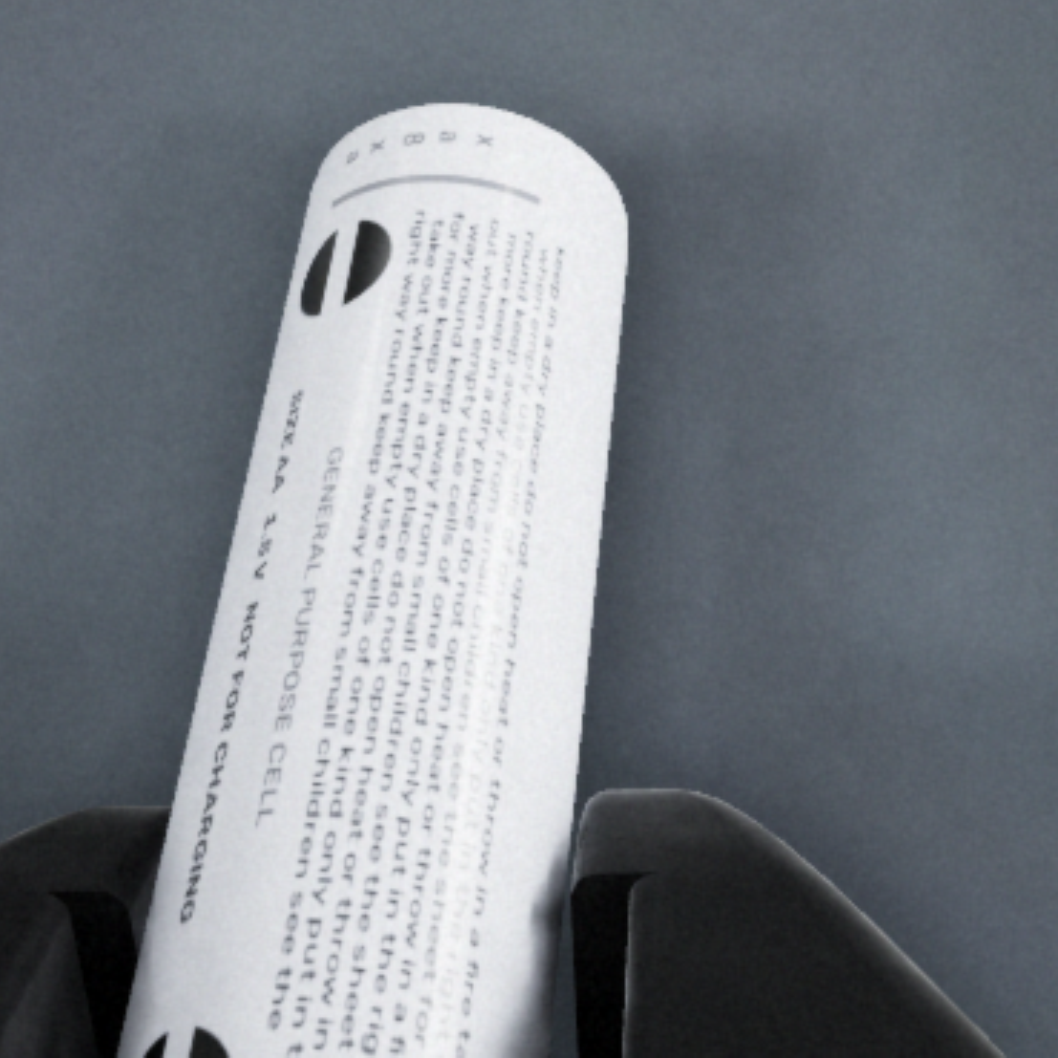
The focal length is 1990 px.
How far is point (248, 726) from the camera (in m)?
0.068
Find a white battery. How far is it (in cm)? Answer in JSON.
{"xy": [328, 758], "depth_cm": 6.6}
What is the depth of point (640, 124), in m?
0.110
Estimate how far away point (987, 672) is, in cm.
9.7
